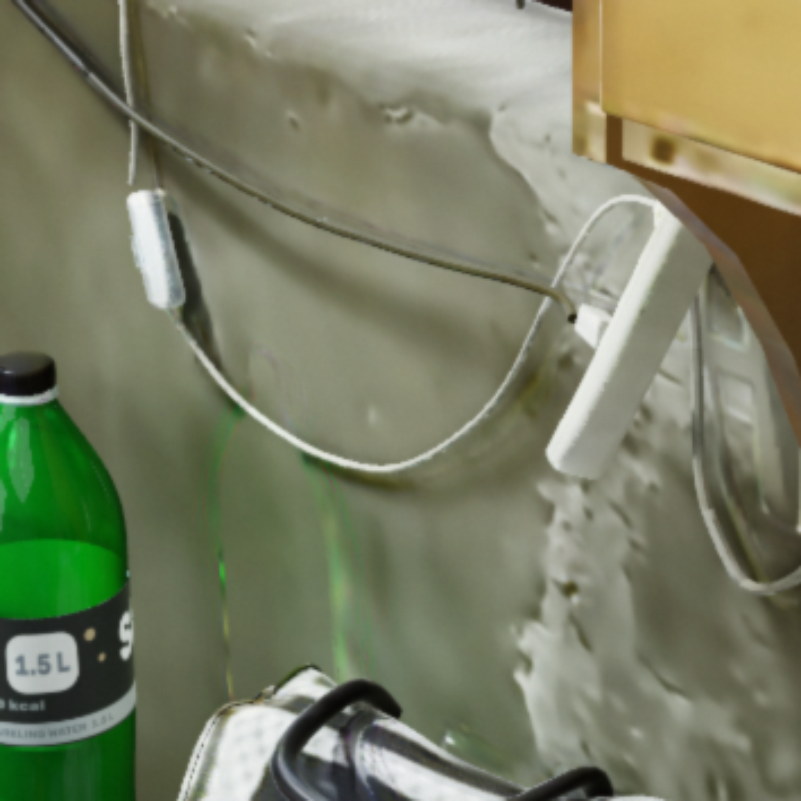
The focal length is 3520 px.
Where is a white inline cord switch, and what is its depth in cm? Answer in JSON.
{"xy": [152, 207], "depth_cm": 172.7}
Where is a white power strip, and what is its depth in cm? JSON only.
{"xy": [639, 340], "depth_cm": 146.3}
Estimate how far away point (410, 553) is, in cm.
170.1
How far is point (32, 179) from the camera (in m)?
1.81
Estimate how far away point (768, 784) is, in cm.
158.4
